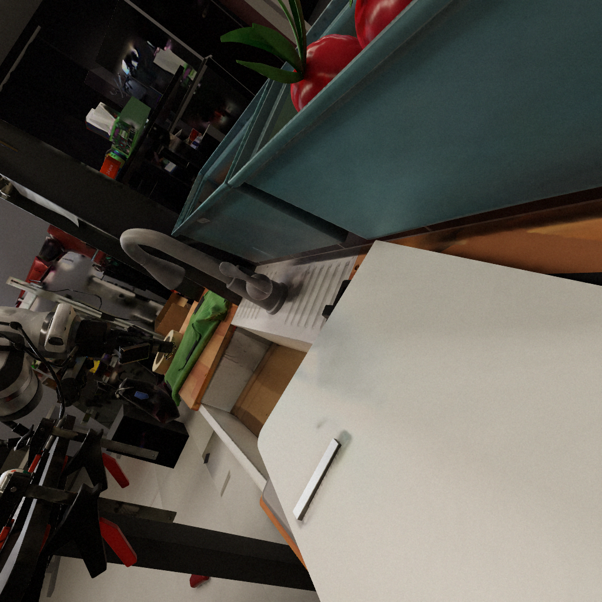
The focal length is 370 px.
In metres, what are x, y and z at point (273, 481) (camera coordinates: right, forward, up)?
(-0.020, 0.272, -0.131)

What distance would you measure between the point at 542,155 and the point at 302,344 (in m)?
0.391

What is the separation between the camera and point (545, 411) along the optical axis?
14.9 centimetres

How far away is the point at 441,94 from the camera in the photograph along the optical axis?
0.455 ft

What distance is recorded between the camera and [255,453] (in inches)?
18.71

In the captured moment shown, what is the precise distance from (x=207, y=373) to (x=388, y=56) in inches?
23.81

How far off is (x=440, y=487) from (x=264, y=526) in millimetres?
1326

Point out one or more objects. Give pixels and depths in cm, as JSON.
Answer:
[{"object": "grey faucet spout", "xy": [163, 267], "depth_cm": 53.4}, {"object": "green cloth", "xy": [213, 309], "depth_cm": 70.5}, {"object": "grey faucet handle", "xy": [257, 287], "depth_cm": 46.2}, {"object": "radish", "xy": [320, 72], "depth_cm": 18.3}, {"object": "teal planter box", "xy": [226, 222], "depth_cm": 38.5}]

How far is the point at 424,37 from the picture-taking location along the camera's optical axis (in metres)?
0.118

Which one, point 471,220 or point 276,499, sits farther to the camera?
point 276,499

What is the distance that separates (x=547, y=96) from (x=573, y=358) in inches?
3.86

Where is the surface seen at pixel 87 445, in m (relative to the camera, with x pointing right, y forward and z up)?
(-0.456, 0.798, -0.308)

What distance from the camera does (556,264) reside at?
0.216 meters

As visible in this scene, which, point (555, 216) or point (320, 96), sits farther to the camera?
point (555, 216)

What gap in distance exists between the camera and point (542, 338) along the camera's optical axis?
0.163 metres

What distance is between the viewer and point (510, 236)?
0.252 metres

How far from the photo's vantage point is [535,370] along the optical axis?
0.159 m

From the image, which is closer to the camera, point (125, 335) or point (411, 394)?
point (411, 394)
